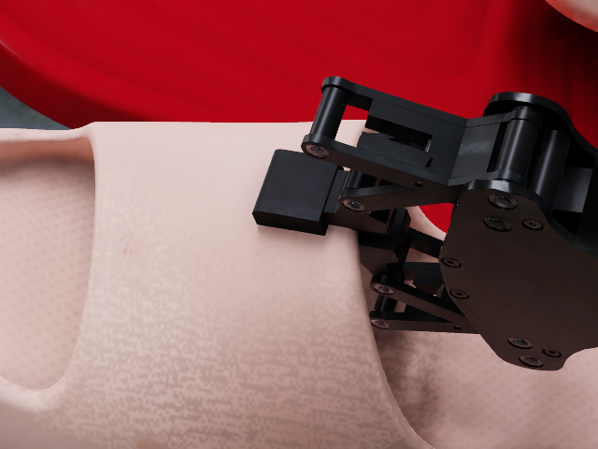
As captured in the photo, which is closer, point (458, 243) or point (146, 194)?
point (458, 243)

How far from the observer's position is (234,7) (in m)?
0.52

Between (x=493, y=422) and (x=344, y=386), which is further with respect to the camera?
(x=493, y=422)

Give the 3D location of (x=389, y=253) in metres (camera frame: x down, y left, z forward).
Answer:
(0.007, -0.022, 0.363)

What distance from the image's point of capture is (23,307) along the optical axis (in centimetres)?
40.1

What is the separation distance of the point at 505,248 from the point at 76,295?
0.446 feet

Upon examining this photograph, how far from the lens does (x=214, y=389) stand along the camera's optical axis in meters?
0.36

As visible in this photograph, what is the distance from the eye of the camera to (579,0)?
1.655 feet

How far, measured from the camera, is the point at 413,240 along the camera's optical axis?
38.1 centimetres

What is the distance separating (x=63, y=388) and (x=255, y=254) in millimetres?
59

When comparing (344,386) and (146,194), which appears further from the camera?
(146,194)

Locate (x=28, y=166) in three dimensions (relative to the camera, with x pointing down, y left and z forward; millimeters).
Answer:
(-17, 78, 428)

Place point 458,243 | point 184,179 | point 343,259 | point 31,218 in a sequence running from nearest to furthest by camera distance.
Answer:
1. point 458,243
2. point 343,259
3. point 184,179
4. point 31,218

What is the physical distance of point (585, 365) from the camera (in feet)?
1.37

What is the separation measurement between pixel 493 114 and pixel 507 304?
5.2 centimetres

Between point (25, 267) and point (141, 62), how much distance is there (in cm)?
10.9

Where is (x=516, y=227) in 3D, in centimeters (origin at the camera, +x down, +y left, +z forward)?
(0.1, -4.7, 31.8)

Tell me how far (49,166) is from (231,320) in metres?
0.10

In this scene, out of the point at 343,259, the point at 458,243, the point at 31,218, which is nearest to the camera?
the point at 458,243

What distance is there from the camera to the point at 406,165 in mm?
320

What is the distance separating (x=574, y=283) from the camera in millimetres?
333

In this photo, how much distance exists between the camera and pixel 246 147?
1.242 feet

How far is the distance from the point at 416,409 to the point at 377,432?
3.9cm
